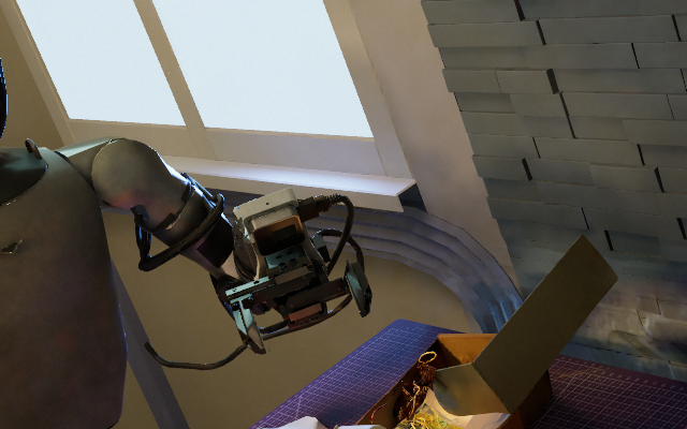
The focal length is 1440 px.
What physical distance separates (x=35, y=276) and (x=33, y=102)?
115.2 cm

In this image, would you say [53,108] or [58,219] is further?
[53,108]

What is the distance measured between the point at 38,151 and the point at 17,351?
19.1 centimetres

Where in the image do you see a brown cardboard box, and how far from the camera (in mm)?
(509, 391), 1109 mm

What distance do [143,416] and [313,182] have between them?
3.764ft

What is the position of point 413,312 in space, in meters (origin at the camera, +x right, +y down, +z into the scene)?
(0.091, 0.127, 1.864)

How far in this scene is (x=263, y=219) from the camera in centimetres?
120.8

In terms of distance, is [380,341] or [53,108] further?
[53,108]

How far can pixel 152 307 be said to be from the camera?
2503 millimetres

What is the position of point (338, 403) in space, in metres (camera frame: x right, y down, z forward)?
(-0.005, 0.194, 1.480)

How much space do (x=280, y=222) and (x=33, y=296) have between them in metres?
0.285

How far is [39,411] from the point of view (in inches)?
55.38

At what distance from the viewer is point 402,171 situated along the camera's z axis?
1.704 meters

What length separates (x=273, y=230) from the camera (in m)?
1.212

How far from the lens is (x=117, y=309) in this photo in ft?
4.733

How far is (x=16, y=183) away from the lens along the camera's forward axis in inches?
53.13

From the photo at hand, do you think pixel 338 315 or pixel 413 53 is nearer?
pixel 413 53

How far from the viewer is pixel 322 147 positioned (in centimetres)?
181.1
